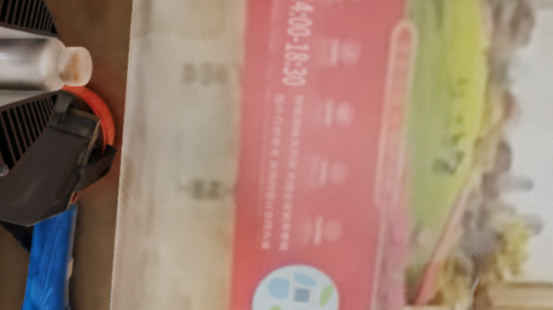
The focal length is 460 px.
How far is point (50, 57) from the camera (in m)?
0.170
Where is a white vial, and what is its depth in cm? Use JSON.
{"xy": [66, 67], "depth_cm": 16.9}
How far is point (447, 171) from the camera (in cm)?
23.2
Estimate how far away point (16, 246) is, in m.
0.401
